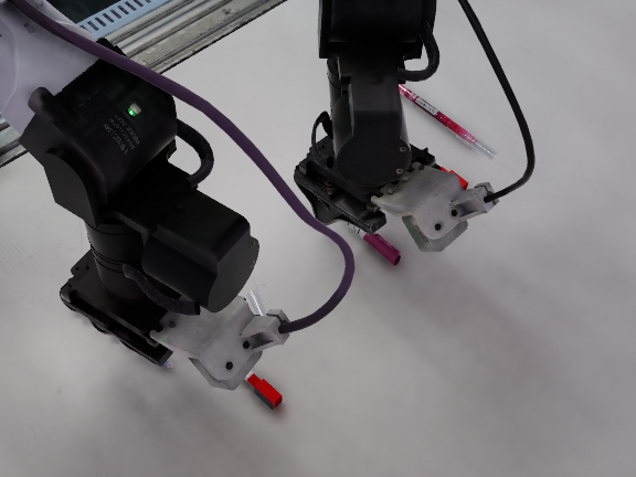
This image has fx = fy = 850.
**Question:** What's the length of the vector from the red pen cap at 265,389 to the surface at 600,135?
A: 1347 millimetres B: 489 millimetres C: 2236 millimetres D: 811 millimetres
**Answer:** B

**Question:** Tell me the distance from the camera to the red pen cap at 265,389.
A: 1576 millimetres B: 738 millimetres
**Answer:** B

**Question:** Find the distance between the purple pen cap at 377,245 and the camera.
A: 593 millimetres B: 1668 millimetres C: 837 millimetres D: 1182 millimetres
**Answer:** C

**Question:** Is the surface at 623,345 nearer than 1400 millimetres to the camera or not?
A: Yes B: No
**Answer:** A

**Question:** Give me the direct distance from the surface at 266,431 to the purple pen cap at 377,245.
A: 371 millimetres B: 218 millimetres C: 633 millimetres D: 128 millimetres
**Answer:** B

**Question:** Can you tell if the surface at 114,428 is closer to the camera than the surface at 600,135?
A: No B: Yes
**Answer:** B

